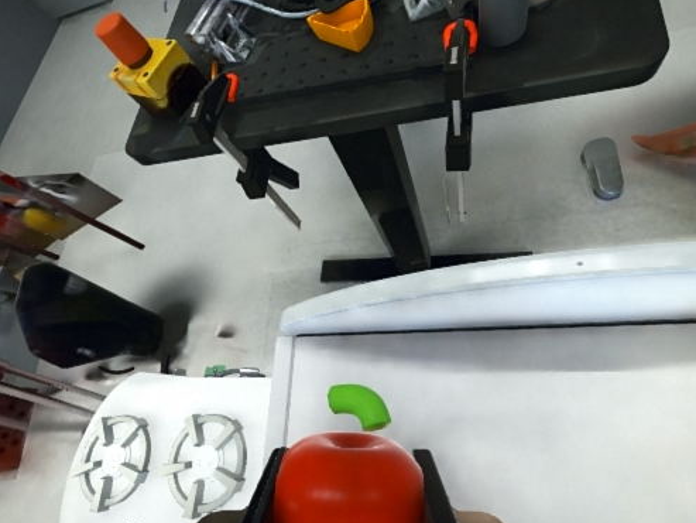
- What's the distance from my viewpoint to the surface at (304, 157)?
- That's 134.6 centimetres.
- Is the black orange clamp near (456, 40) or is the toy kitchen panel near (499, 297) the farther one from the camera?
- It's the black orange clamp.
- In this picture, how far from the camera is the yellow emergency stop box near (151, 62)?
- Around 42.1 centimetres.
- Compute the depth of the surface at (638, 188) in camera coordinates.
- About 93.2 centimetres from the camera.
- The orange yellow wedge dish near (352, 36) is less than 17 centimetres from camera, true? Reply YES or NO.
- NO
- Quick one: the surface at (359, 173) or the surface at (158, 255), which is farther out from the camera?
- The surface at (158, 255) is farther.
